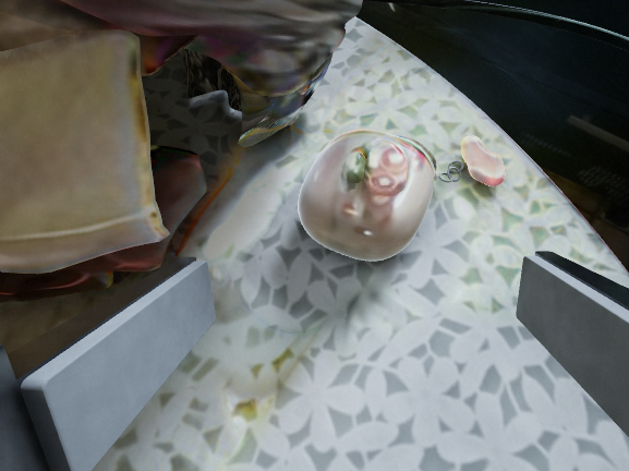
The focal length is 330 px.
**Question:** The spot at pixel column 507, row 10 — how much sideways and how much up or down to line up?
**Answer:** Go 9.3 cm to the right and 12.0 cm up.

**Question:** The rounded pinkish trinket located at column 390, row 173 — how much sideways and how much up or down to line up?
**Answer:** Go 1.1 cm to the right and 2.7 cm up.

**Question:** The spot at pixel column 228, row 52 — how much sideways and how much up or down to line up?
**Answer:** Go 3.8 cm to the left and 6.1 cm up.

**Question:** The spot at pixel column 215, row 48 — how much sideways and how much up or down to line up?
**Answer:** Go 3.9 cm to the left and 6.1 cm up.

**Question:** Along the approach vector, what's the offset from the TCP to the rounded pinkish trinket located at column 390, row 173?
**Answer:** 4.5 cm along the approach axis.

